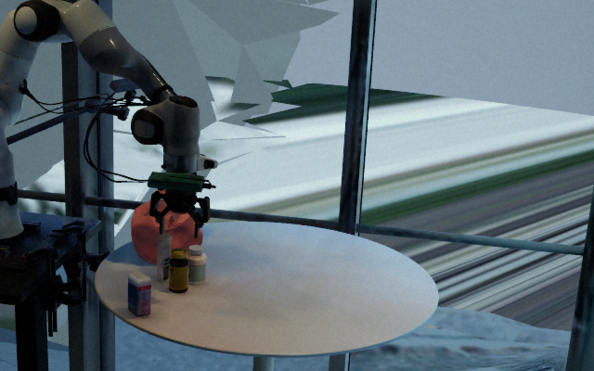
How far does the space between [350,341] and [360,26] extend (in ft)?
4.18

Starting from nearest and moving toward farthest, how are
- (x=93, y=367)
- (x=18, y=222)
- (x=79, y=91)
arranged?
1. (x=18, y=222)
2. (x=79, y=91)
3. (x=93, y=367)

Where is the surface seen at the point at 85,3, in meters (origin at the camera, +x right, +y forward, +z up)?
(-0.522, 2.332, 0.451)

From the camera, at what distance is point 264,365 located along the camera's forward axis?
2566mm

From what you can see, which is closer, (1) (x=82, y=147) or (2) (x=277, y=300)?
(2) (x=277, y=300)

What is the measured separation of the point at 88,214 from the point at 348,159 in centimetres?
101.4

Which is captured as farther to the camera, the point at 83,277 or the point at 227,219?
the point at 227,219

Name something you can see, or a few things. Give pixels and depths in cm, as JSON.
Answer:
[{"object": "bottle", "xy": [179, 272], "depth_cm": 235.0}]

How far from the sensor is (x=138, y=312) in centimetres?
221.3

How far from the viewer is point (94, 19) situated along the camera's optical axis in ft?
7.59

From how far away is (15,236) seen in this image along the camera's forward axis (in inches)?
105.18

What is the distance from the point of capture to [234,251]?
8.792 feet

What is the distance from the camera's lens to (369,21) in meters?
3.08

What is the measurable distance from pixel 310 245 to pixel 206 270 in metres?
0.37

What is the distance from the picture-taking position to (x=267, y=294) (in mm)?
2401

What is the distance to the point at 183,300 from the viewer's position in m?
2.33

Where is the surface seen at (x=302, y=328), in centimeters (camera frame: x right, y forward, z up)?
(1.2, 221.9, -33.7)

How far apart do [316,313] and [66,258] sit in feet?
2.50
